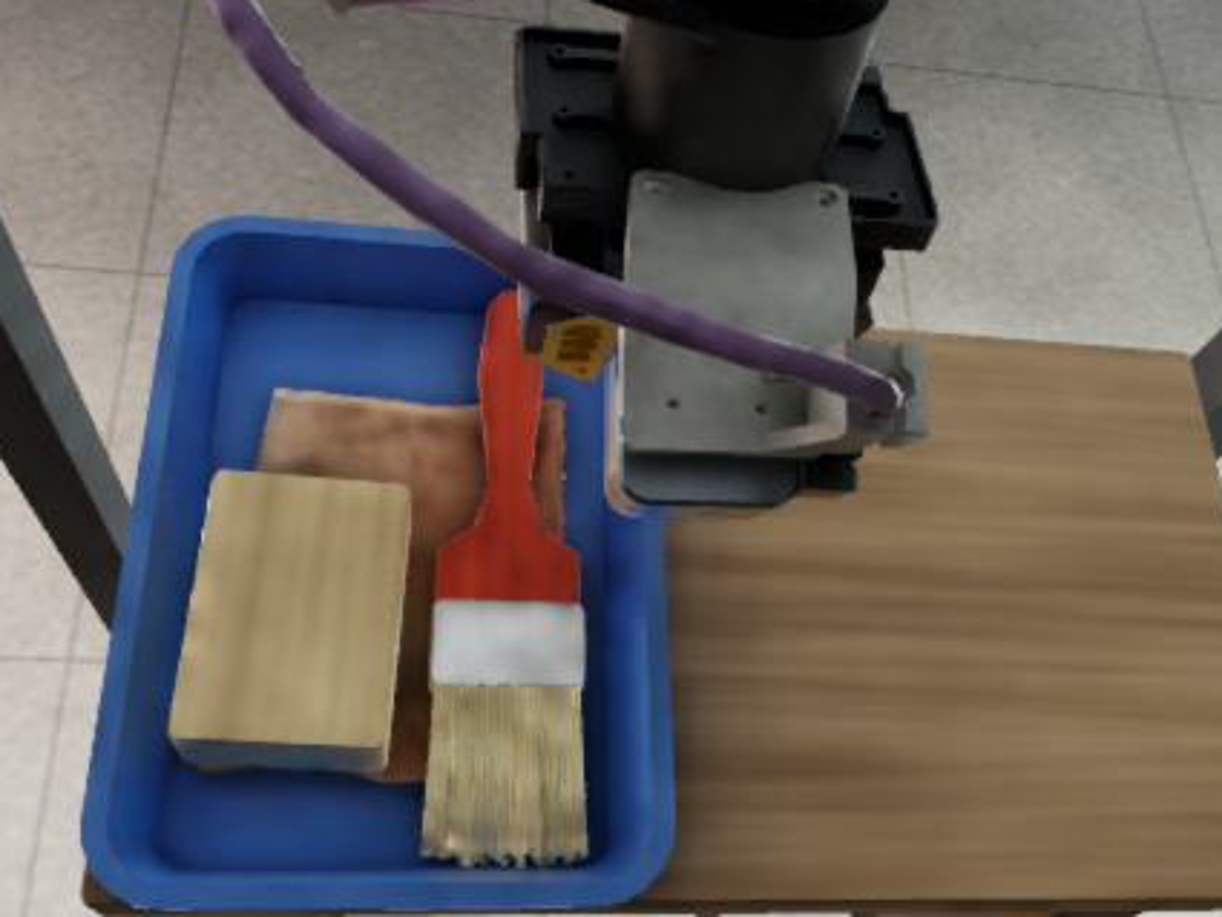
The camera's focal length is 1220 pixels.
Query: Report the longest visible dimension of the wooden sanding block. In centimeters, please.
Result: roughly 9.0 cm
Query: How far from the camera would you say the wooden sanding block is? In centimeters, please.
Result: roughly 37.0 cm
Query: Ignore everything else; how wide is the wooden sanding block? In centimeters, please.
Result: roughly 6.3 cm
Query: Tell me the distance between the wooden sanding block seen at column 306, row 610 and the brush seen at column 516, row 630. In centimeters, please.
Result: roughly 6.7 cm
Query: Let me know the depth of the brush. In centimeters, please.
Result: roughly 39.5 cm
